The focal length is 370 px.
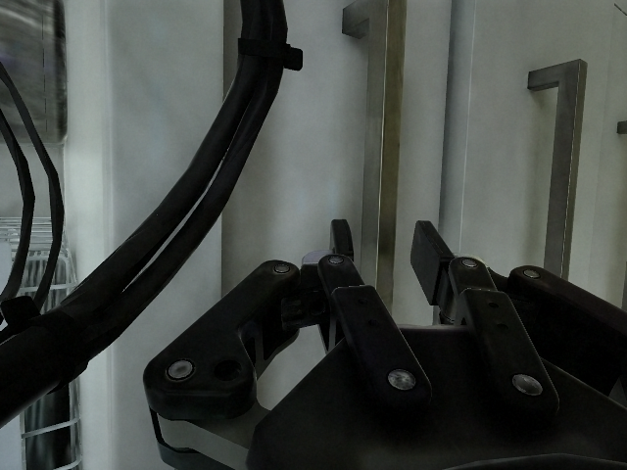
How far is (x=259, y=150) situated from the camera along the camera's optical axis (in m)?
0.17

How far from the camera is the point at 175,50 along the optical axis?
120mm

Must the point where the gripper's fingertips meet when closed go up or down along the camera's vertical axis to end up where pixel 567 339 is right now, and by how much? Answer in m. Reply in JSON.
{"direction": "down", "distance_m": 0.031}

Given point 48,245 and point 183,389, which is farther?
point 48,245

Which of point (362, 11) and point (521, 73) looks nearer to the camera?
point (362, 11)

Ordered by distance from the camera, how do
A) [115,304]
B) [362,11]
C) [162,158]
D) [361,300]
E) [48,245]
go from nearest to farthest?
[115,304]
[361,300]
[162,158]
[362,11]
[48,245]

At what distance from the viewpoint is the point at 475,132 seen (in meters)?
0.24

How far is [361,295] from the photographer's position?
10.0cm

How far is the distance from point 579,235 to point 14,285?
0.41 meters

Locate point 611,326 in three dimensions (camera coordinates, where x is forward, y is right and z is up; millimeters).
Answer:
(98, 79, -24)

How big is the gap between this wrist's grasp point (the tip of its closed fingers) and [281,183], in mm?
53

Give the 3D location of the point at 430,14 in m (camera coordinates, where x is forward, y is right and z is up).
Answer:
(0.224, 0.071, 0.134)

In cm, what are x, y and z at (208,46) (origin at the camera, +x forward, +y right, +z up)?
(12.6, -3.6, 6.4)

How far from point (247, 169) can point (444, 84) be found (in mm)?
149

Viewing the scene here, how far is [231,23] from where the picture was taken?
0.16m

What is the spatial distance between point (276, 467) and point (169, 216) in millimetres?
55

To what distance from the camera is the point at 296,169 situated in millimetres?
181

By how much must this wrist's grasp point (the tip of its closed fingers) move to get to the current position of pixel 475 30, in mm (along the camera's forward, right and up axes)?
(55, 69, 127)

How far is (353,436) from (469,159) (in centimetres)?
20.8

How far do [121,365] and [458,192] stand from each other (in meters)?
0.21

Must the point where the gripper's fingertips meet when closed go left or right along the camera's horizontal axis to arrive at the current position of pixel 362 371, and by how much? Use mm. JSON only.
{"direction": "left", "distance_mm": 20}

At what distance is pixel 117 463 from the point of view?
4.79 inches

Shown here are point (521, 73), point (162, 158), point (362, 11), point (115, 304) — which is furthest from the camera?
point (521, 73)

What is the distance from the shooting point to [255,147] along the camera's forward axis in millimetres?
168

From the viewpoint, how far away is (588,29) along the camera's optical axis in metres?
0.32

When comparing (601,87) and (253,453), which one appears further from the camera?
(601,87)

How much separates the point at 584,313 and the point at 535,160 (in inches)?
8.61
